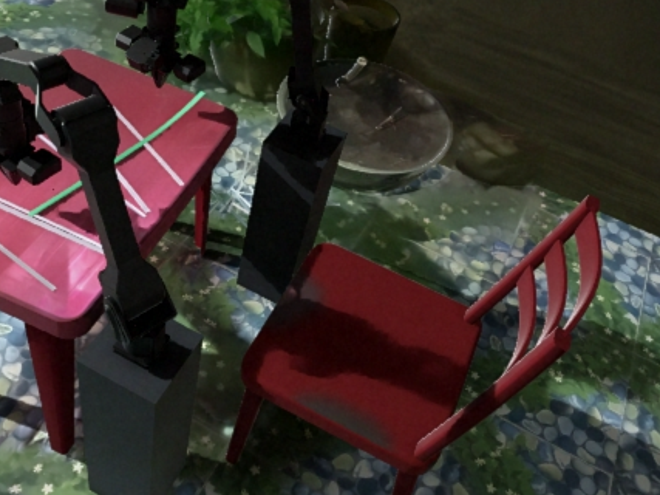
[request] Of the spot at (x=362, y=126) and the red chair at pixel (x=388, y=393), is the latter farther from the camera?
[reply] no
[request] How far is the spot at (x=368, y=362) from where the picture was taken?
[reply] approx. 51.9 inches
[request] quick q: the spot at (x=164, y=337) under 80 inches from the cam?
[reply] yes
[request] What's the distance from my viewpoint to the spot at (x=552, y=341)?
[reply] approx. 36.7 inches
